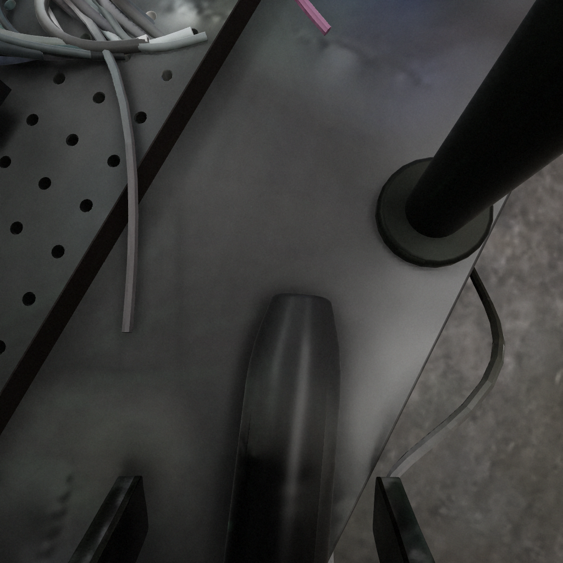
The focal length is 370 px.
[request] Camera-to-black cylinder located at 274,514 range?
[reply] About 126 millimeters
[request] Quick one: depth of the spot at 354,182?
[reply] About 183 millimeters
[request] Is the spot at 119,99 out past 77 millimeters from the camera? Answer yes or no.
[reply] Yes
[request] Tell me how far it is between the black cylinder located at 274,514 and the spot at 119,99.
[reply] About 191 millimeters
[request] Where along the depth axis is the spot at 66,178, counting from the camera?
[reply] About 180 millimeters
